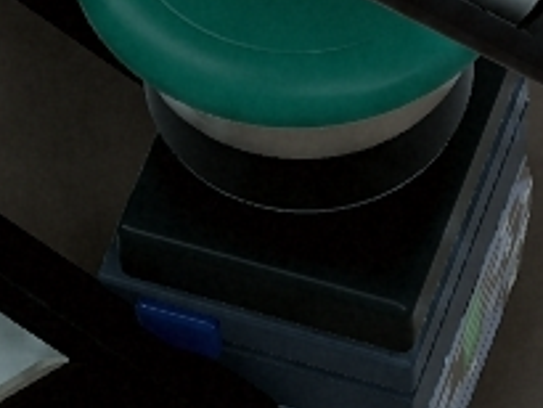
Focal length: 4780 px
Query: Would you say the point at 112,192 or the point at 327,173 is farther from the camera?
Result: the point at 112,192
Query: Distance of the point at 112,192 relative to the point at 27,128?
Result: approx. 0.012 meters
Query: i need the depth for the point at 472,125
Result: approx. 0.432 meters
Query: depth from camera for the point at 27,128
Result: approx. 0.489 meters
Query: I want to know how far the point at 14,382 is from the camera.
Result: approx. 0.432 meters
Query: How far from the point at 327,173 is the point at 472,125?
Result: approx. 0.024 meters
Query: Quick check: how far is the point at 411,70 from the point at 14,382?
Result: approx. 0.056 meters
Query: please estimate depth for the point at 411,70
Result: approx. 0.397 meters
